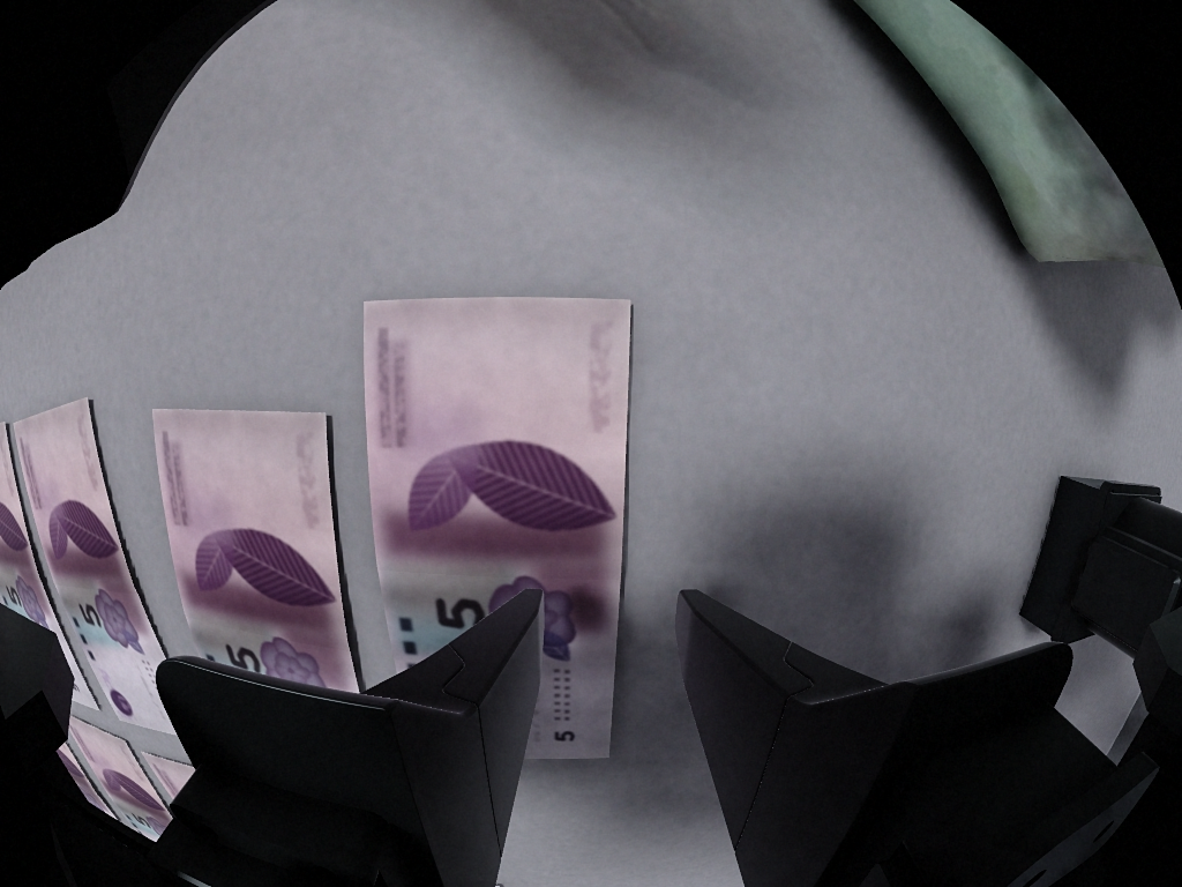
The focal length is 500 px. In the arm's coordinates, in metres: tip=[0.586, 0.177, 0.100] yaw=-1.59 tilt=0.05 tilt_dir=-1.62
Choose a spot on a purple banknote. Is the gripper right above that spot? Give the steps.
Purple banknote: pixel (107, 639)
Where the gripper would land: (603, 578)
Gap right in the picture: about -0.192 m
Gap up in the picture: about -0.046 m
Picture right, in the arm's axes = (cos(yaw), sin(yaw)) = (cos(-1.59), sin(-1.59)) = (-0.019, -1.000)
Picture up, in the arm's axes = (-sin(yaw), cos(yaw)) = (1.000, -0.019)
Move = gap right * picture right + gap up * picture up = -0.192 * (-0.019, -1.000) + (-0.046) * (1.000, -0.019) = (-0.042, 0.193) m
Target = tip + move = (0.586, 0.177) + (-0.042, 0.193) = (0.544, 0.370) m
Distance to move = sqrt((-0.042)^2 + 0.193^2) = 0.198 m
Lined up (within 0.02 m)? 0.198 >= 0.02, so no
